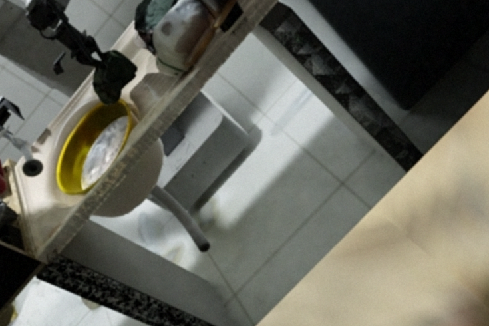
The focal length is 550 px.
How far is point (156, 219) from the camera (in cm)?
269.5
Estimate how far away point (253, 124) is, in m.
2.525
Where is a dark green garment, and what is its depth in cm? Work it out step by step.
Position in the image: (117, 76)
Edges: (97, 94), (125, 55)
Span in the image = sqrt((125 - 97)**2 + (94 - 55)**2) = 48 px
Actual span ~ 13.5 cm
Distance = focal length * actual span / span in the image = 550 * 13.5 / 48 = 154.7 cm
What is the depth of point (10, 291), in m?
1.530
